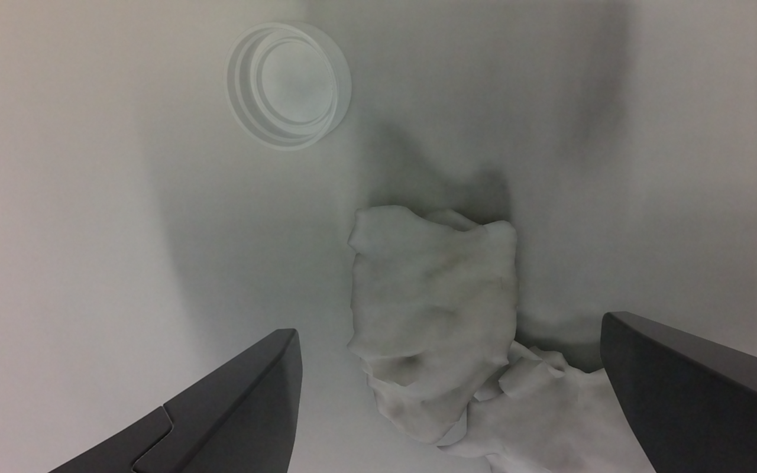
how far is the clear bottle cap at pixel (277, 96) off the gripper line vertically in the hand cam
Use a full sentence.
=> Measured in the wrist cam image, the clear bottle cap at pixel (277, 96)'s vertical distance from the end effector's aim line is 45 millimetres up.
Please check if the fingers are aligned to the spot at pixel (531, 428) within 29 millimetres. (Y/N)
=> N
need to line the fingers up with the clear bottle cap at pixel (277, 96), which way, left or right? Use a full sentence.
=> To line up with the clear bottle cap at pixel (277, 96), the gripper must shift left.
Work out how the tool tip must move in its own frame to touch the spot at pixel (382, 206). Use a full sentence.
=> Seen from the gripper's frame, the fingertips reach the spot at pixel (382, 206) by moving 13 millimetres to the left, 22 millimetres up and 24 millimetres forward.
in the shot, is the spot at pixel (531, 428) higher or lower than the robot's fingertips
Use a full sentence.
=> The spot at pixel (531, 428) is lower in the shot.
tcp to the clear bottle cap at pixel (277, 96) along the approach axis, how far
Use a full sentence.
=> Along where the gripper points, the separation between its tips and the clear bottle cap at pixel (277, 96) is 51 millimetres.
